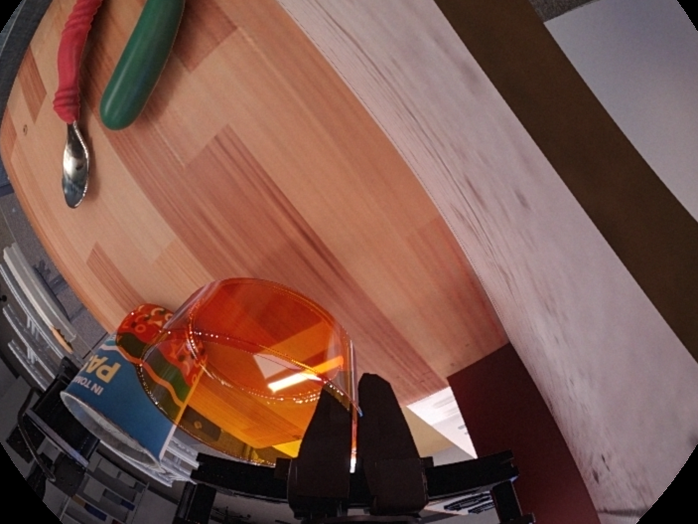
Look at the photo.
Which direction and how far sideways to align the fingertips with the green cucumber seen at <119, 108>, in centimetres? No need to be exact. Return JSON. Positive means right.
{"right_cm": -10}
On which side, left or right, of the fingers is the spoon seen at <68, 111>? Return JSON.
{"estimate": "left"}
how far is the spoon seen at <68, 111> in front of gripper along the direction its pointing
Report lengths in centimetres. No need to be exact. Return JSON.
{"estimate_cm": 3}
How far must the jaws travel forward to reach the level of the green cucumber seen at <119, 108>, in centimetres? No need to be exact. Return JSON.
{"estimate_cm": 3}
